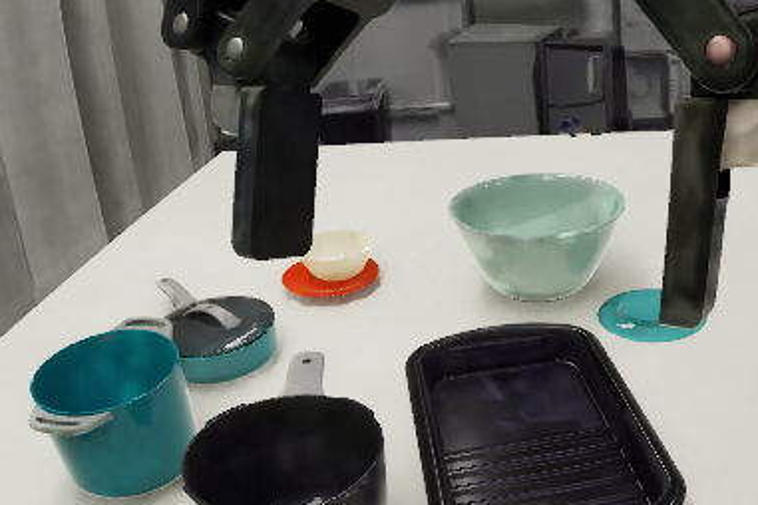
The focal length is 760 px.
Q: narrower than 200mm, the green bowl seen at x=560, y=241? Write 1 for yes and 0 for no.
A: 1
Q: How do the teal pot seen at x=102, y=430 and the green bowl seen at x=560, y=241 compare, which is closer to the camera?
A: The teal pot, it seems.
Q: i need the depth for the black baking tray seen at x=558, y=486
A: Its depth is about 466mm.
